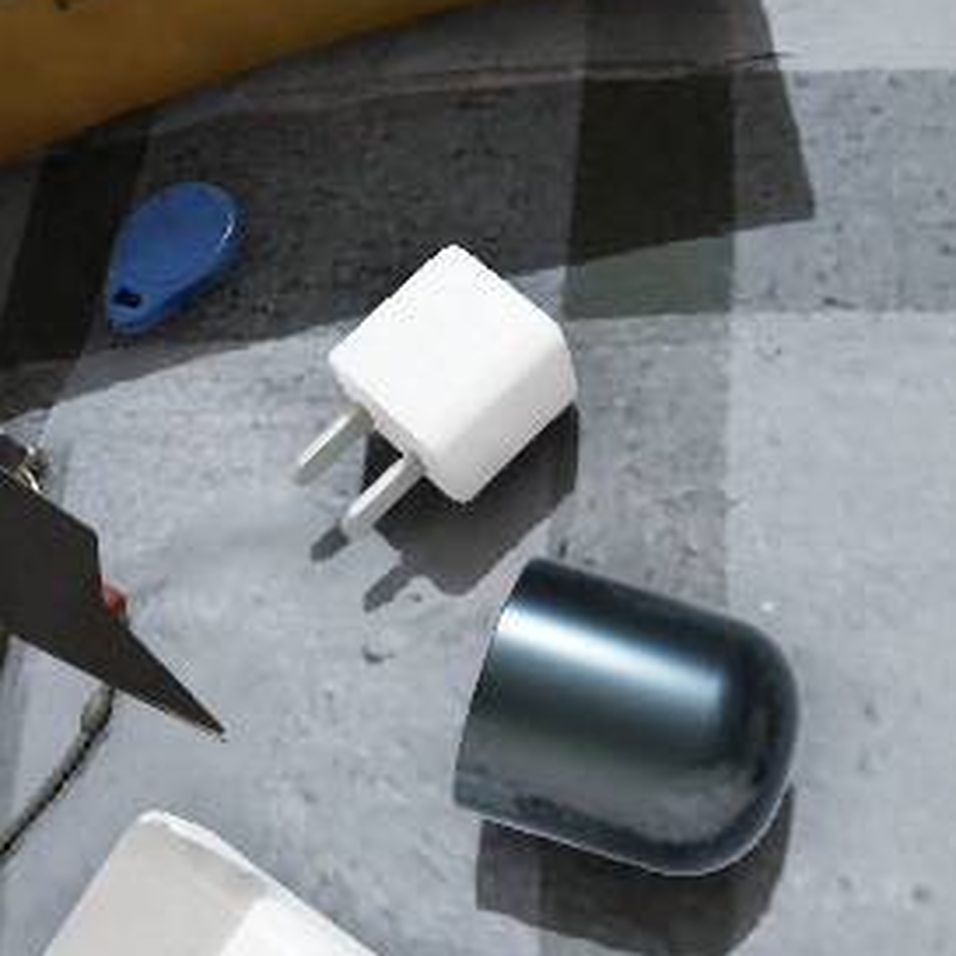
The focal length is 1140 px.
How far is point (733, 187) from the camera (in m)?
0.192
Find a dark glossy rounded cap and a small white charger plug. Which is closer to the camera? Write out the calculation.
Dark glossy rounded cap: pixel (604, 712), depth ≈ 14.0 cm
Small white charger plug: pixel (453, 407), depth ≈ 16.1 cm
Compare the depths: 14.0 < 16.1
Closer to the camera: dark glossy rounded cap
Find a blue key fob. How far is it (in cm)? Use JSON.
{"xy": [169, 246], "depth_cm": 20.1}
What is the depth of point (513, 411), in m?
0.168
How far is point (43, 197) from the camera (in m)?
0.218
